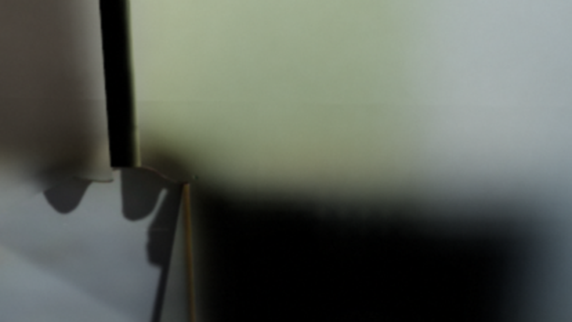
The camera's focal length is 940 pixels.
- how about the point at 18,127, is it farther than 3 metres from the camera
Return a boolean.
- false
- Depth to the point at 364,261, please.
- The depth of the point at 364,261 is 2.68 metres.
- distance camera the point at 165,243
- The point at 165,243 is at a depth of 2.64 metres.
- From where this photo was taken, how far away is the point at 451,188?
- The distance between the lens and the point at 451,188 is 2.58 metres.
